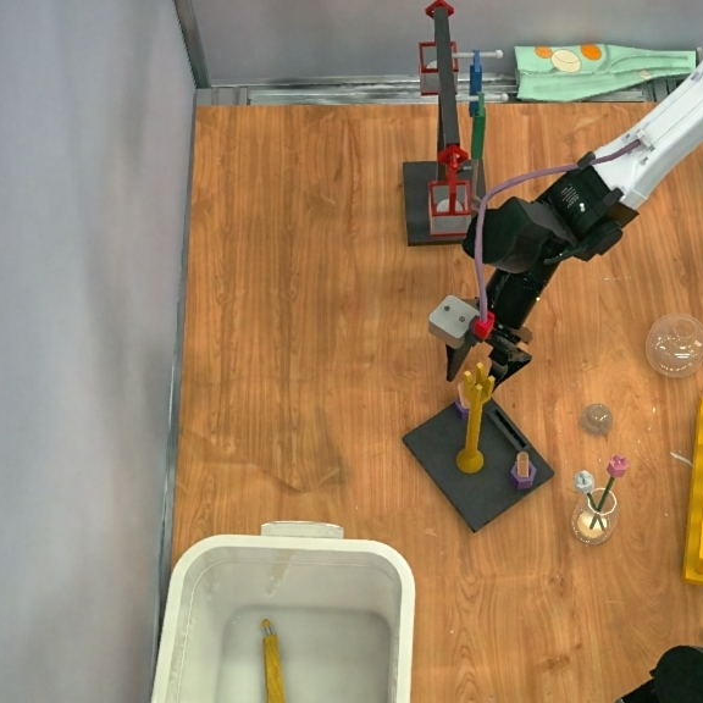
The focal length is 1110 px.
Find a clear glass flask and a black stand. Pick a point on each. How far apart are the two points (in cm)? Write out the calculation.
Clear glass flask: at (664, 346), depth: about 134.2 cm
Black stand: at (465, 464), depth: about 129.6 cm
Difference across the image: about 27.8 cm
Depth difference = 134.2 - 129.6 = 4.6 cm
Total distance = sqrt(difference across the image^2 + depth difference^2) = sqrt(27.8^2 + 4.6^2) = 28.2 cm
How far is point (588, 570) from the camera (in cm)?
126.8
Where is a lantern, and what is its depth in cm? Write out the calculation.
Pixel: (459, 212)
Opposite edges: (429, 190), (469, 190)
Apparent span = 469 - 429 = 40 px
Real span: about 4.6 cm
Depth = focal length * real span / apparent span = 1110 * 4.6 / 40 = 127.7 cm
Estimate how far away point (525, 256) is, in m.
1.130
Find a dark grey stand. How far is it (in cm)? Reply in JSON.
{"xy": [444, 114], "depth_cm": 123.1}
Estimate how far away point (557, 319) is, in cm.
141.7
